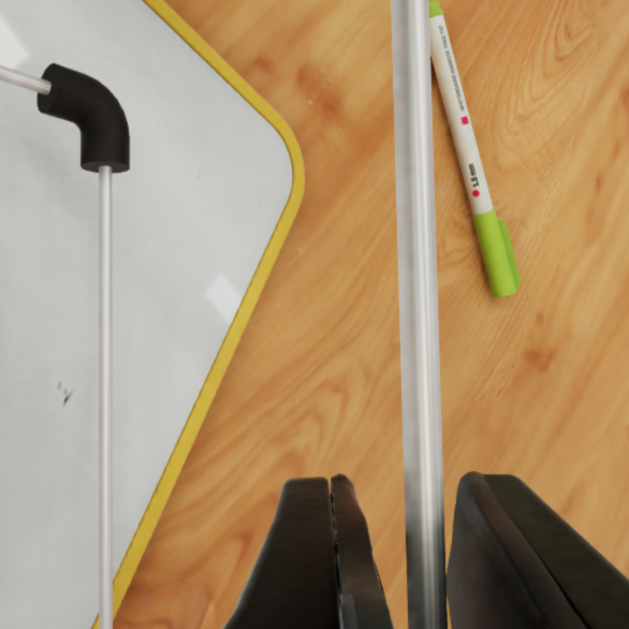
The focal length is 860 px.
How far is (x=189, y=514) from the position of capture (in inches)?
11.83

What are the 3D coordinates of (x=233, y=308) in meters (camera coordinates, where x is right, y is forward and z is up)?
(-0.030, 0.313, 0.002)

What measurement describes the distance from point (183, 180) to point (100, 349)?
0.389 feet

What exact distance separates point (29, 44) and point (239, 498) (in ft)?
0.562

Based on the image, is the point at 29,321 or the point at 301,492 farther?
the point at 29,321

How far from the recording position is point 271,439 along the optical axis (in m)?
0.328

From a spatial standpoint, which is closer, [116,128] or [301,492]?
[301,492]

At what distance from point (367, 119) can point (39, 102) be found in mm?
201

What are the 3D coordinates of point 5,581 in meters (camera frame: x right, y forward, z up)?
(-0.091, 0.250, -0.079)

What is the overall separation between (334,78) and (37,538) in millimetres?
216

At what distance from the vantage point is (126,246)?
0.284 metres

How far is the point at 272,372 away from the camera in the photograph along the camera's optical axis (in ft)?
1.081

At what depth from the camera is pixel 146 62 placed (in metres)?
0.293

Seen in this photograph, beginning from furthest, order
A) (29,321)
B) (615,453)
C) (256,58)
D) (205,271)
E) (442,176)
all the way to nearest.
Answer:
(615,453)
(442,176)
(256,58)
(205,271)
(29,321)

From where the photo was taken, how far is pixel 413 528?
0.068 m

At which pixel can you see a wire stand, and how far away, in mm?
(414,199), 70 mm

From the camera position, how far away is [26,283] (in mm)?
259

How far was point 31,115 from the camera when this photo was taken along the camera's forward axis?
0.263 metres
